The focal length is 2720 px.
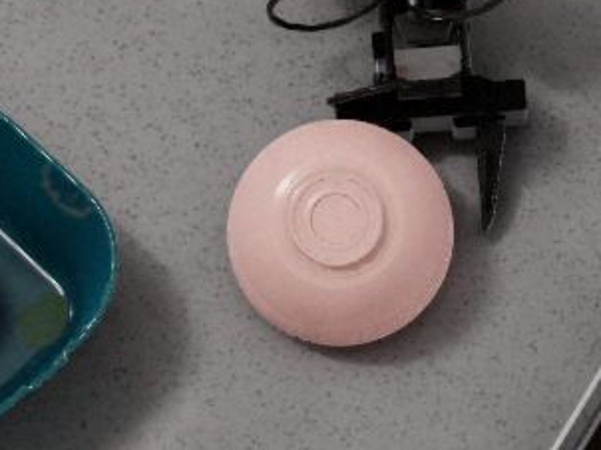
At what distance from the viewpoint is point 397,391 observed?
1.74 m

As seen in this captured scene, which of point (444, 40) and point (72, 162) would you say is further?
point (72, 162)

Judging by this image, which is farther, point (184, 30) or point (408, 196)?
point (184, 30)

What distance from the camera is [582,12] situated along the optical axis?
1.85m

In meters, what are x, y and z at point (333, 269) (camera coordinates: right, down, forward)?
(0.020, 0.028, 1.686)

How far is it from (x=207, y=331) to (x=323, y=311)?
0.10m

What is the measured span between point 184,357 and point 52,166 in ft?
0.50

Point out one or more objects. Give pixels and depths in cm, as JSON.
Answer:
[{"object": "pink bowl", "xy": [359, 192], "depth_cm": 168.6}]

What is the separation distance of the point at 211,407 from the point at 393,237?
0.17 m

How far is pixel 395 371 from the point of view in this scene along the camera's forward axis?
1748mm

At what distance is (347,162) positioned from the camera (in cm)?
169.5

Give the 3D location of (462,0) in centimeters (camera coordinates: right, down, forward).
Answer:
(10.5, -14.5, 176.6)

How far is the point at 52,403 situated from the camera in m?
1.75

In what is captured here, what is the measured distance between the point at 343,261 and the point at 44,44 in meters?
0.30

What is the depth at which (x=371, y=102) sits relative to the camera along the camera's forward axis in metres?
1.77

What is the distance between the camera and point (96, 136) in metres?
1.82

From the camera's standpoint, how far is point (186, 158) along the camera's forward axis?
1.81 m
